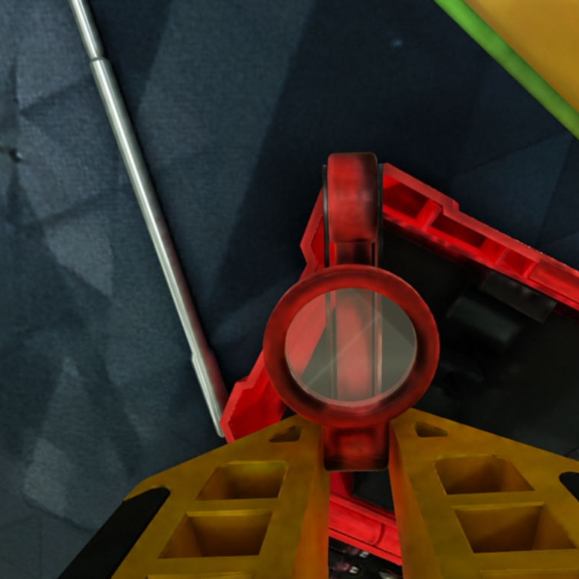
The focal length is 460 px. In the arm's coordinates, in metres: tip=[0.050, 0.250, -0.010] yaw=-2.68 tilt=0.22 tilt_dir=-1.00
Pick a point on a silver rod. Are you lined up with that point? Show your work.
Silver rod: at (88, 32)
Spot straight below the gripper: (353, 349)
Offset right in the image ≈ -0.059 m
Offset up in the image ≈ 0.085 m
Image right, in the arm's axes = (cos(yaw), sin(yaw)) = (cos(-2.68), sin(-2.68)) = (-0.895, -0.445)
Image up, in the arm's axes = (-sin(yaw), cos(yaw)) = (0.445, -0.895)
Move = offset right * image right + offset up * image up = -0.059 * (-0.895, -0.445) + 0.085 * (0.445, -0.895) = (0.091, -0.050) m
New position = tip + move = (0.050, 0.250) + (0.091, -0.050) = (0.141, 0.200) m
Length of the move = sqrt(0.091^2 + (-0.050)^2) = 0.104 m
Lined up (within 0.02 m)? 0.104 >= 0.02, so no
